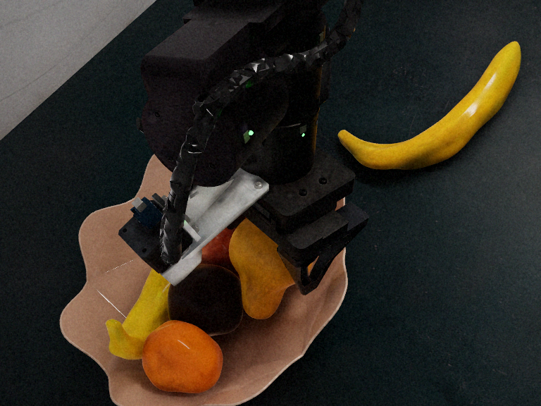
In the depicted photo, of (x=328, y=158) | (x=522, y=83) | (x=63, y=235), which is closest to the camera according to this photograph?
(x=328, y=158)

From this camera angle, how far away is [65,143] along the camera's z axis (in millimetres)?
752

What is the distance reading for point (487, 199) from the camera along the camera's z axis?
0.543 meters

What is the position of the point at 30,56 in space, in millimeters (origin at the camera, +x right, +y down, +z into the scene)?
(-306, -186, 826)

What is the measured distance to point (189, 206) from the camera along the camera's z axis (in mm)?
408

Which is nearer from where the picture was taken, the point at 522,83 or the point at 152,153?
the point at 522,83

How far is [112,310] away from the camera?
55.8cm

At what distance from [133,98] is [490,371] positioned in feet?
1.616

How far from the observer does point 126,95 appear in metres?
0.763

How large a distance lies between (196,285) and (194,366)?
0.210 feet

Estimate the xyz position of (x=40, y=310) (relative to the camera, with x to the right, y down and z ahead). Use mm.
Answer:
(-225, 105, 634)

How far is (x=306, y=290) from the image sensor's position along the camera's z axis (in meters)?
0.482

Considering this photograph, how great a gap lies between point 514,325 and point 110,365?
314 mm

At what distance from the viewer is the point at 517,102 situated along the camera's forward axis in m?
0.584

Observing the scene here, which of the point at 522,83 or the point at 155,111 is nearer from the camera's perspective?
the point at 155,111

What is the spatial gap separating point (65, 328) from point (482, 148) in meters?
0.385

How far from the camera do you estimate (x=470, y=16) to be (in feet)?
2.153

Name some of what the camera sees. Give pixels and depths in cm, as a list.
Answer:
- large yellow banana [460, 118]: 55.6 cm
- orange fruit [188, 370]: 47.2 cm
